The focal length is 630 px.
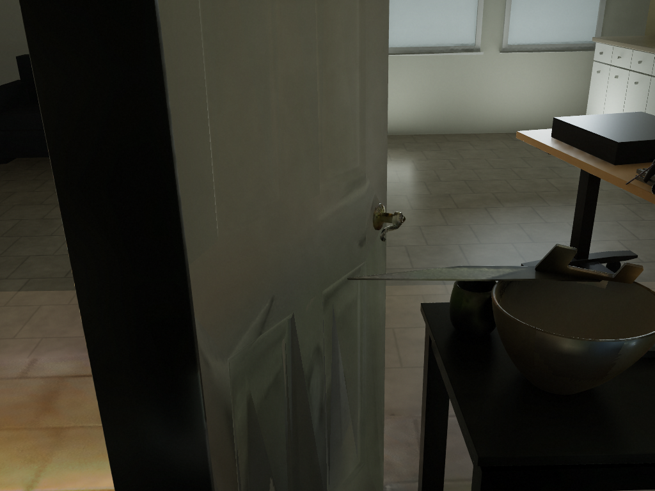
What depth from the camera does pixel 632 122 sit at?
8.787 feet

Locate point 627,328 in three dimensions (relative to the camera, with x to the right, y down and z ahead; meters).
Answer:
(0.530, 0.146, 1.112)

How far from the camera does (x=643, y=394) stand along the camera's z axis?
1.093 meters

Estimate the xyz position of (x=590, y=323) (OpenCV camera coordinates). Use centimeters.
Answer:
(48.9, 14.5, 117.4)

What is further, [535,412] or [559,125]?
[559,125]

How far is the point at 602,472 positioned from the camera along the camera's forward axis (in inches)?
38.25

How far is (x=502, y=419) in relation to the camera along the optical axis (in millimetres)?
1037

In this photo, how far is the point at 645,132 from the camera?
8.260ft

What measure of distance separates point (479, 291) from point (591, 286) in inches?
8.86

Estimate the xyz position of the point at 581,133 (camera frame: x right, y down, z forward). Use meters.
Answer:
(1.050, -0.464, 2.602)

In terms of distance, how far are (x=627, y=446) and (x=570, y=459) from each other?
9.4 cm

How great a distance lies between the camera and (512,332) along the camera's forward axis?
102.5 centimetres

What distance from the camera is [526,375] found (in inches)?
42.69

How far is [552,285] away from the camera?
47.24 inches

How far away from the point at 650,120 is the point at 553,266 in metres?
1.919

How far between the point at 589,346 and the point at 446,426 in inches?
23.89

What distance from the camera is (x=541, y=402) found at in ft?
3.533

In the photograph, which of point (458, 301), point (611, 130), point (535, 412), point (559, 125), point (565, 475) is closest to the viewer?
point (565, 475)

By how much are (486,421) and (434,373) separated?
0.383m

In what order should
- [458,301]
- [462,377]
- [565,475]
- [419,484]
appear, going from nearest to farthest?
[565,475], [462,377], [458,301], [419,484]

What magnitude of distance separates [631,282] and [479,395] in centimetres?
33.5

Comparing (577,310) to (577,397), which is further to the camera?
(577,310)

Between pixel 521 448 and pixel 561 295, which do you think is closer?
pixel 521 448
